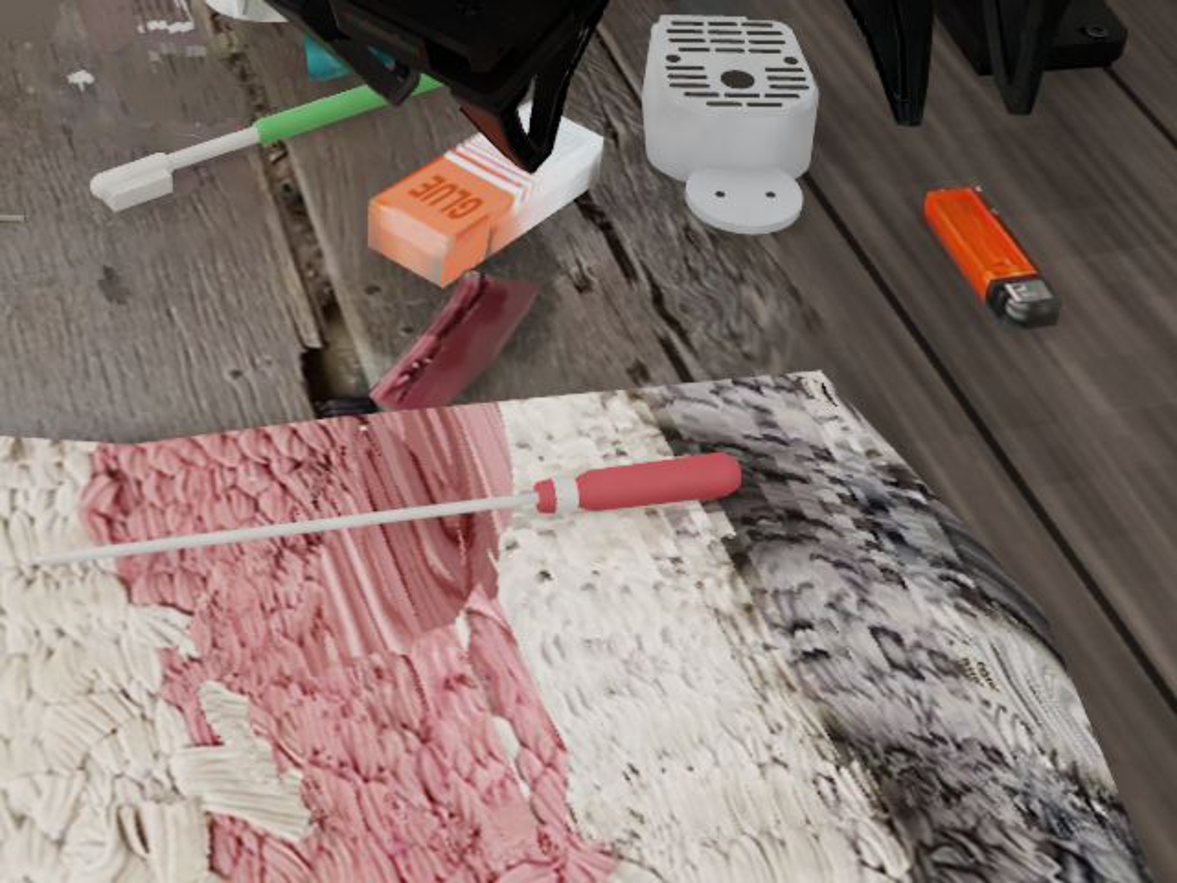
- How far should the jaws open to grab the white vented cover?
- 2.8 inches.
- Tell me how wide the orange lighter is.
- 1.0 inches.
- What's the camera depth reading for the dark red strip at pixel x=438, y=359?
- 32.6 inches.
